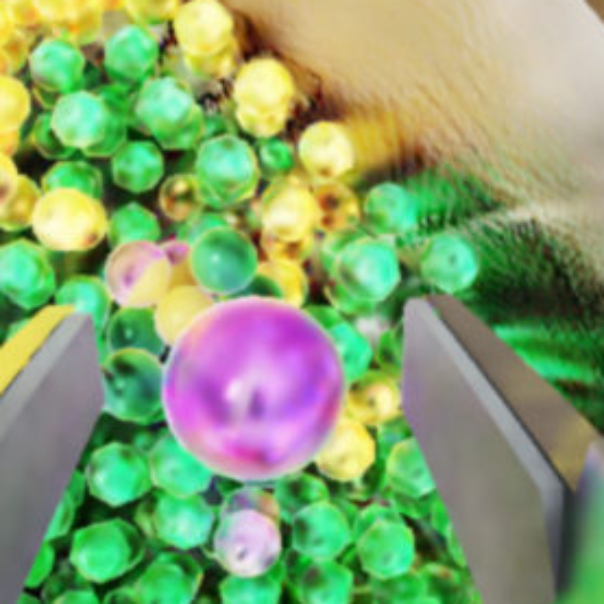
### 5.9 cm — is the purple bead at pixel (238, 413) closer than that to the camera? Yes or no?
No

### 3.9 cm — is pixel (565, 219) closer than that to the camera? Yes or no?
No

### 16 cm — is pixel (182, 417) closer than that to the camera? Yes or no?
Yes

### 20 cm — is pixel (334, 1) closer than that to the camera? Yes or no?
Yes

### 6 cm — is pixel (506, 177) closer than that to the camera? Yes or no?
No

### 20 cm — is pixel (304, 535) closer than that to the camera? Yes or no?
Yes

